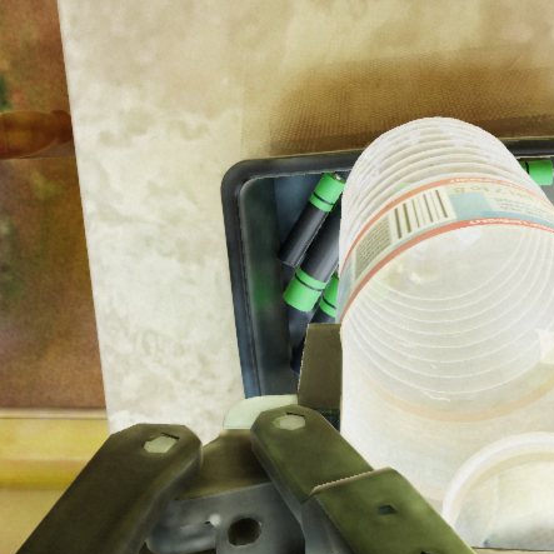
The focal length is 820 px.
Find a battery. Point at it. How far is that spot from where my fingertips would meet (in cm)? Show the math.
Where the fingertips would meet: pixel (484, 358), depth ≈ 17.3 cm
Battery: pixel (302, 225), depth ≈ 34.9 cm
Forward = object depth − fingertip depth = 34.9 − 17.3 = 17.6 cm
Right of the fingertips ≈ -5.1 cm
Down from the fingertips ≈ -4.4 cm
Straight-line distance = √(forward² + right² + down²) = √(17.6² + (-5.1)² + (-4.4)²) = 18.8 cm
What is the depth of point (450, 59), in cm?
34.0
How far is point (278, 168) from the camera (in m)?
0.305
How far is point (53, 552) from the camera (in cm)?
9.3
